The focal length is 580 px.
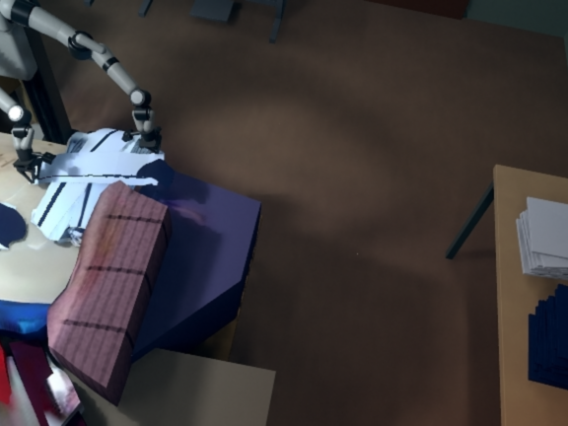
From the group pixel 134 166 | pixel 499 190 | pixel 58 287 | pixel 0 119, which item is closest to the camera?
pixel 58 287

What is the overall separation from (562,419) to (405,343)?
998 mm

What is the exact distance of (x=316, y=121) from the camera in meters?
3.671

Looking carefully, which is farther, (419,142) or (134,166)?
(419,142)

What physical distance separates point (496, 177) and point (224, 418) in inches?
60.57

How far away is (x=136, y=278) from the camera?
197.5 cm

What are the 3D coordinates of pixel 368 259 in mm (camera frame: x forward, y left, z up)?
(3157, -462, -256)

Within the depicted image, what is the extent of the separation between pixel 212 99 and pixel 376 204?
124.4 centimetres

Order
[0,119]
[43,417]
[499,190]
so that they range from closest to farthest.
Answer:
1. [43,417]
2. [499,190]
3. [0,119]

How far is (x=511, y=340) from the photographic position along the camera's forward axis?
6.963 feet

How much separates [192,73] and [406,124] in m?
1.432

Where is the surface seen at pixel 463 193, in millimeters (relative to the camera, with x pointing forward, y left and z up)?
(3462, -1086, 116)

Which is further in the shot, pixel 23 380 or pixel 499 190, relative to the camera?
pixel 499 190

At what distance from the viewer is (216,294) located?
213.7 cm

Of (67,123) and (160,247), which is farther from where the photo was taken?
(67,123)

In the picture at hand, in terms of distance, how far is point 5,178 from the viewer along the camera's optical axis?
232.9cm

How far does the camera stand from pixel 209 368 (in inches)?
80.56

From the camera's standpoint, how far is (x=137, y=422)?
192.9 centimetres

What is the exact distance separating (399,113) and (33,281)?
8.253 feet

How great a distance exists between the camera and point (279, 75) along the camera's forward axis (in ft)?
12.682

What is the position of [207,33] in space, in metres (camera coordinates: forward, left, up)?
(4.026, 0.527, 1.244)

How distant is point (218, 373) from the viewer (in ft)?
6.691

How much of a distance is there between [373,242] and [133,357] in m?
1.619
